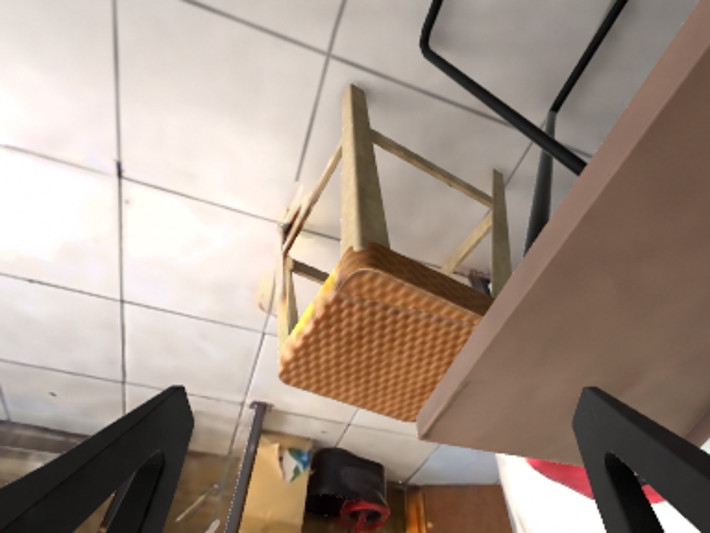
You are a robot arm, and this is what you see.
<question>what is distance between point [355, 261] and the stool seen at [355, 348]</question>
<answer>15.2 centimetres</answer>
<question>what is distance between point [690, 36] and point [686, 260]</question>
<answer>8.3 centimetres</answer>
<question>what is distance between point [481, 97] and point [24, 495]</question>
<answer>65.3 centimetres</answer>
